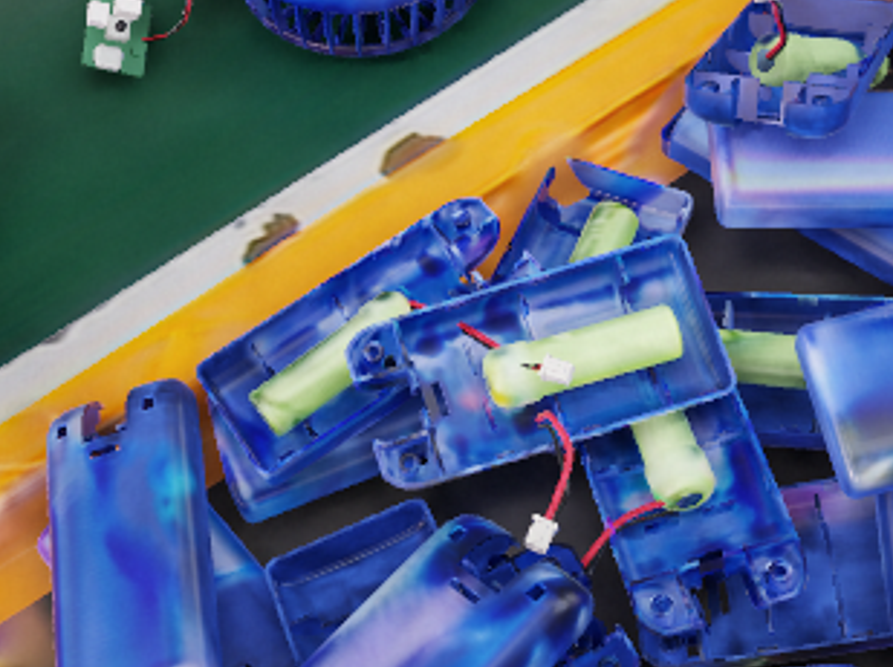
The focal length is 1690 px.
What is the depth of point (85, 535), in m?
0.43
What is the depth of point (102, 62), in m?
0.53
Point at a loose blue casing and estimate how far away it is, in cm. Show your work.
Location: (643, 472)
Opposite edges: (587, 553), (776, 489)
Span in the image = √((776 − 587)² + (553 − 489)²) = 200 px
Real span ≈ 4.9 cm
Depth = focal length × real span ÷ span in the image = 1690 × 4.9 ÷ 200 = 41.4 cm
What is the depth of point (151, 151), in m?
0.52
